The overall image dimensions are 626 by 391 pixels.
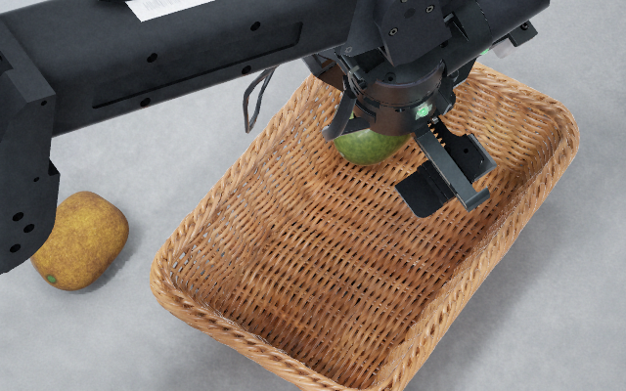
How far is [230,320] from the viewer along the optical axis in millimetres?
1209

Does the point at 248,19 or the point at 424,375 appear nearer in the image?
the point at 248,19

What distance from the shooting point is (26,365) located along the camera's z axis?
120.6 centimetres

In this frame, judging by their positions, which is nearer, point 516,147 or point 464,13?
point 464,13

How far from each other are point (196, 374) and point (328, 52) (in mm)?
256

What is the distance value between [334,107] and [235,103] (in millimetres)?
96

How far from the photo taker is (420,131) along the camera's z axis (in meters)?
1.07

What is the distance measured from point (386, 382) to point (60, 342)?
0.816 ft

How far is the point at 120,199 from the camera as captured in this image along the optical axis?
50.62 inches

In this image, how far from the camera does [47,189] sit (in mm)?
828

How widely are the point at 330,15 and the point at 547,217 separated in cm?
42.7

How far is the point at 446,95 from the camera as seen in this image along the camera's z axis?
1036 millimetres

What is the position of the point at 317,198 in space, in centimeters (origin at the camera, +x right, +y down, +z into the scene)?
(0.3, 0.3, 127.2)

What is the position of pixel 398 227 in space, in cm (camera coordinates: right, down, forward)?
(6.2, 2.3, 125.5)

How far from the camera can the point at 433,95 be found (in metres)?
1.03

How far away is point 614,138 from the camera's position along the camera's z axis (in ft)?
4.30

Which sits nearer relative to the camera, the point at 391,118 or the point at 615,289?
the point at 391,118
